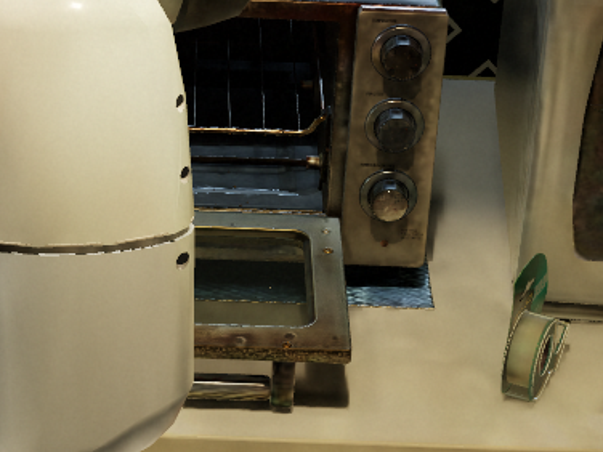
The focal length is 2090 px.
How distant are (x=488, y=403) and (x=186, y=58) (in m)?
0.51

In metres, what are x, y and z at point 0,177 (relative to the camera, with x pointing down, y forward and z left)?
(-0.019, 0.816, 0.118)

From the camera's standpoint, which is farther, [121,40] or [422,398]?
[422,398]

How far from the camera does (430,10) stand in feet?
5.13

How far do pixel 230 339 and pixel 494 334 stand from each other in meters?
0.25

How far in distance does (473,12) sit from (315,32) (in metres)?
0.34

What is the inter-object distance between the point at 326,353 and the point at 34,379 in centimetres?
66.9

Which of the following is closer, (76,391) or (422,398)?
(76,391)

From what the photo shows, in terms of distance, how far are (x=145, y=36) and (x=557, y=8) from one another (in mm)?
745

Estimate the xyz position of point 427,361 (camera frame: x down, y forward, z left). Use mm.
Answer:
(104, 1597, -96)

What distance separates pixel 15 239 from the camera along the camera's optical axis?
2.685ft

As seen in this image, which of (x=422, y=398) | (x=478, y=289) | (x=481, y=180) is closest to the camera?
(x=422, y=398)

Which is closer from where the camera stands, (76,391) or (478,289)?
(76,391)

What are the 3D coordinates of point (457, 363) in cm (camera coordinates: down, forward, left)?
(10.5, 159.7, -12.0)

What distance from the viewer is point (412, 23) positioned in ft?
5.13

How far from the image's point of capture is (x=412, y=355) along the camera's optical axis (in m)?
1.60

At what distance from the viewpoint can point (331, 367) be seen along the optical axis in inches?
62.25

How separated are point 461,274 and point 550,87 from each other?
0.23m

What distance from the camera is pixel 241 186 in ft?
5.55

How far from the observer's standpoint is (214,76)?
1.87 metres

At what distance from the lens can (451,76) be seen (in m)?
2.06

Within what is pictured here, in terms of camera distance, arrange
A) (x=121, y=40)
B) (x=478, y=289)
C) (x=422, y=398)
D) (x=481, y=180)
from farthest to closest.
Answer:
(x=481, y=180), (x=478, y=289), (x=422, y=398), (x=121, y=40)

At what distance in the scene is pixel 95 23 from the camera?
81.4 cm
